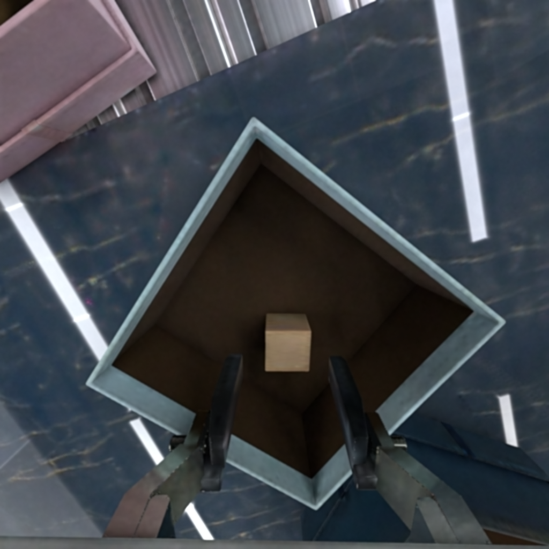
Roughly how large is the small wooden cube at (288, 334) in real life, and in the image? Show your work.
Real size: about 4.0 cm
Endpoints: (288, 313), (288, 370)
Size in pixels = 370 - 313 = 57 px
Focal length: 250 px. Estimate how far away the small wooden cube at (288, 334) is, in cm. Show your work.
Depth = focal length * real size / size in pixels = 250 * 4.0 / 57 = 17.5 cm
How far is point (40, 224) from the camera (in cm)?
17.9
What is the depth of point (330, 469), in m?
0.15
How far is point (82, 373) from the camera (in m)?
0.21
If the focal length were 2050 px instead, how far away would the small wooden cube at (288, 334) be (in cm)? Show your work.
Depth = focal length * real size / size in pixels = 2050 * 4.0 / 57 = 143.9 cm
